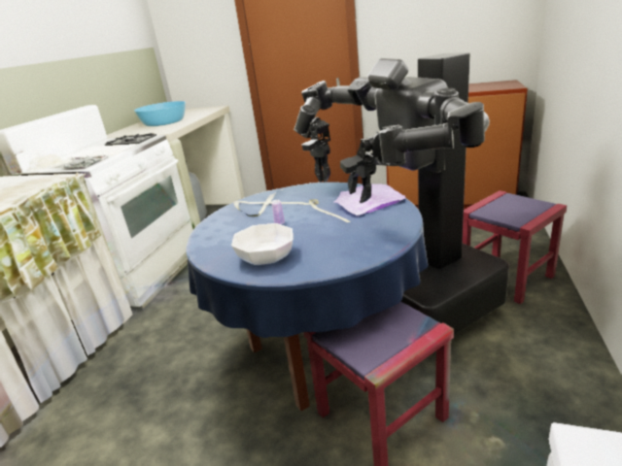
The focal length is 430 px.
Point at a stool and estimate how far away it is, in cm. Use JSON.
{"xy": [367, 362], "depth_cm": 147.9}
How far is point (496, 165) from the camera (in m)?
3.295
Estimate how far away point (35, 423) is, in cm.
201.2
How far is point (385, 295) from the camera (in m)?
1.564
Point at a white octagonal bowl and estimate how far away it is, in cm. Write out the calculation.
Location: (245, 246)
Edge pixels: (232, 247), (292, 241)
Apparent span = sqrt((292 - 232)^2 + (247 - 241)^2) = 60 px
True span ≈ 21.8 cm
Depth = focal length * true span / apparent span = 430 * 21.8 / 60 = 156.2 cm
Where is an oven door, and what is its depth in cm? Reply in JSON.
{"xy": [135, 214], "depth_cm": 268.1}
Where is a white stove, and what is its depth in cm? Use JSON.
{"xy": [163, 251], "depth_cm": 296.9}
